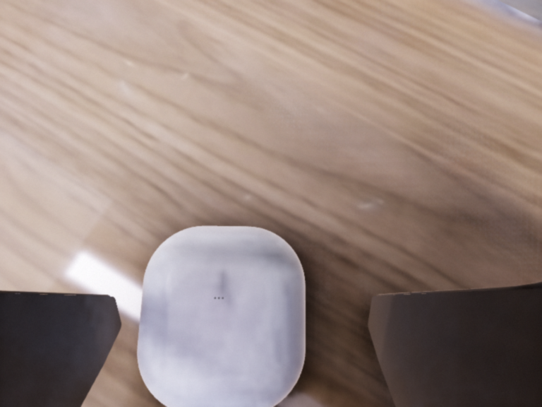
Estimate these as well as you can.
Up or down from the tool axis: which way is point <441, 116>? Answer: The gripper should go up.
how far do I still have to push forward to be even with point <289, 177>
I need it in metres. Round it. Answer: Approx. 0.04 m.
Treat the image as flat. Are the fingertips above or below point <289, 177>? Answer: In the image, the fingertips are below point <289, 177>.
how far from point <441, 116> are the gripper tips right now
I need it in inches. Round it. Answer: Approximately 4 in.
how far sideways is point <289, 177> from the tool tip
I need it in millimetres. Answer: It comes to 14 mm right.
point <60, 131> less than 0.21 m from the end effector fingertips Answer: yes
